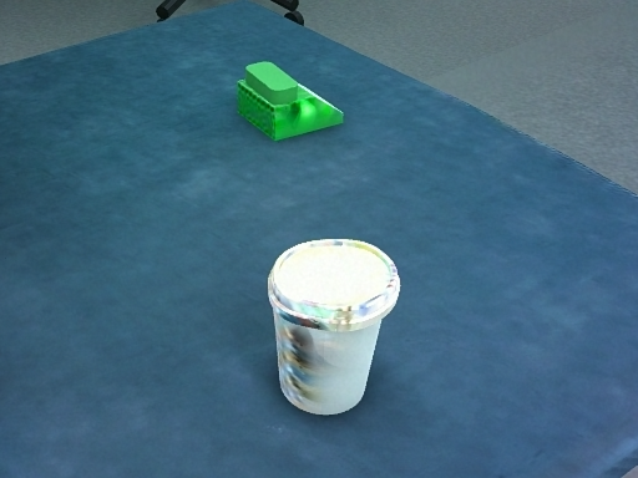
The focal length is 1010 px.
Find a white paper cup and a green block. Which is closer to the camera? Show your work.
White paper cup: pixel (325, 380), depth ≈ 61.8 cm
Green block: pixel (289, 106), depth ≈ 91.4 cm
Depths: 61.8 < 91.4
Answer: white paper cup
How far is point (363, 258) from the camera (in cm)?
62.4
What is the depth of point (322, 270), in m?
0.613
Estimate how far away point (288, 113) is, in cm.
91.7
